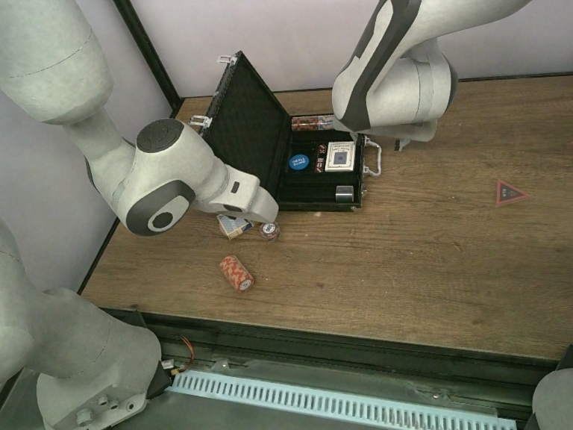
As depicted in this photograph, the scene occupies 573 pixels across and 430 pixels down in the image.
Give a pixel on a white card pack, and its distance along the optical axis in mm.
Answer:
[339, 151], 878 mm

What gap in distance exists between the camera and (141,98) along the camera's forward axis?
3.602 ft

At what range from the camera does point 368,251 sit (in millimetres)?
737

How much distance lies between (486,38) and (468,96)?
143mm

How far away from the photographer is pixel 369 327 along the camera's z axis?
0.649m

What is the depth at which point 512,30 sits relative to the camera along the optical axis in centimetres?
89.5

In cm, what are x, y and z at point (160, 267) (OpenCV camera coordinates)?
(-27.8, 11.6, 81.7)

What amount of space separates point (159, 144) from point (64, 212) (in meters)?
0.479

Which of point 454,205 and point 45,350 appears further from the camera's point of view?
point 454,205

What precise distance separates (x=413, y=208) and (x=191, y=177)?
465 mm

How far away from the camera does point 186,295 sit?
29.99 inches

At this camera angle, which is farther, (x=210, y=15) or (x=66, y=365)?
(x=210, y=15)

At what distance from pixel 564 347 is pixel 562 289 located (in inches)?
3.96

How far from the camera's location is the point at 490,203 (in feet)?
2.450

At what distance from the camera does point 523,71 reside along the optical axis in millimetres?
971

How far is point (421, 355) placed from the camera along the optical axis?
61.4 centimetres

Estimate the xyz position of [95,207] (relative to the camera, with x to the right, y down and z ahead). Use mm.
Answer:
(-483, -20, 935)

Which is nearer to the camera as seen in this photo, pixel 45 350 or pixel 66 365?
pixel 45 350
